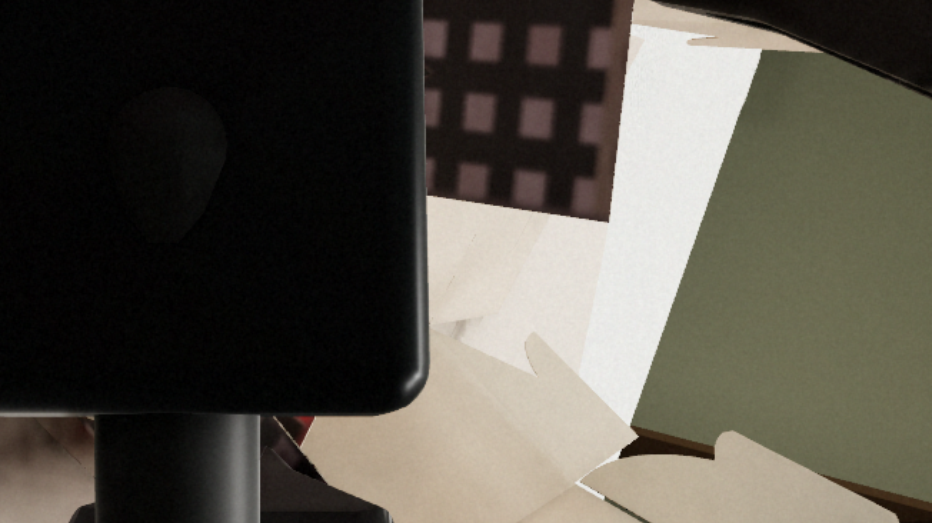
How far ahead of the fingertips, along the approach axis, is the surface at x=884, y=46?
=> 1.2 inches.
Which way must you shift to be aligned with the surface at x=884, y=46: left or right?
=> Right.
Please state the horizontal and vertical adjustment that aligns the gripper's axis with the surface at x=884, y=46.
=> 5.1 inches right and 3.3 inches up.
